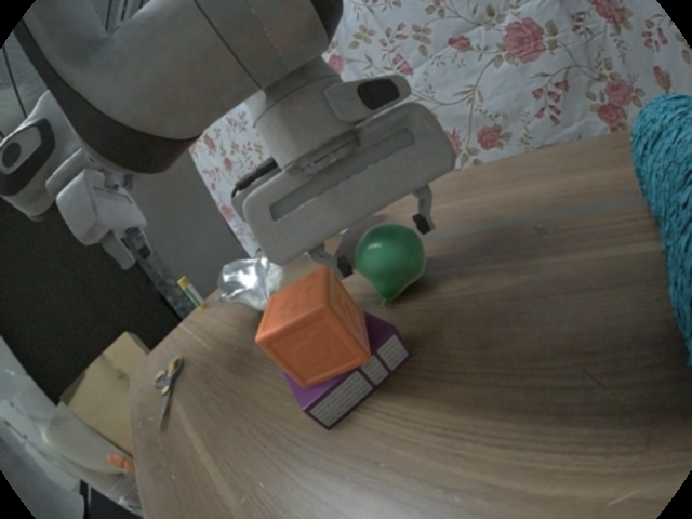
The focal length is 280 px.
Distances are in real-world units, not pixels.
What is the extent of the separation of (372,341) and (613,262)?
0.198 meters

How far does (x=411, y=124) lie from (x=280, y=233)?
14.8 cm

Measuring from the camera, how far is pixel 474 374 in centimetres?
15.5

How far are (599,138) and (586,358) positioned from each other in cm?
42.1

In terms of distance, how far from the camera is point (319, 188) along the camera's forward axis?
234mm

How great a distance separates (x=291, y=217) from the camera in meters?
0.240

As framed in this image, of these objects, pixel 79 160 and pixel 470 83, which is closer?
pixel 79 160

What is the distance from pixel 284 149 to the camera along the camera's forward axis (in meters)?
0.201

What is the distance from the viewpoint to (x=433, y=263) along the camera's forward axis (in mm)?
293

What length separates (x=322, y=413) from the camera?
6.70 inches

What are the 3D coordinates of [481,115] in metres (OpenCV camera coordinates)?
(0.261, -0.278, 0.444)

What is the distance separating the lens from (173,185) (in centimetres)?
169.2

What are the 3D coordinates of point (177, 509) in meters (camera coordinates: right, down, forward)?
(-0.150, 0.223, 0.143)

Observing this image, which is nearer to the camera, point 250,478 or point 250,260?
point 250,478

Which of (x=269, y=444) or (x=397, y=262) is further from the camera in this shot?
(x=397, y=262)

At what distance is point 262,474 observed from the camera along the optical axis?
0.160m

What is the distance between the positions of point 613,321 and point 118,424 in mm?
1743
